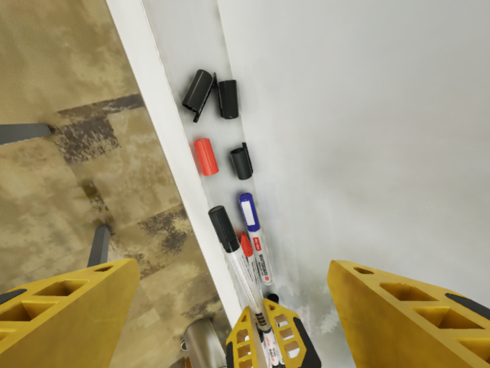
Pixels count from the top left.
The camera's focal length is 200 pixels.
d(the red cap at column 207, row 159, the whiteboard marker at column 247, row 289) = 12.7 cm.
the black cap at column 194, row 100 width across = 1.8 cm.
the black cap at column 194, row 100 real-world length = 3.4 cm.
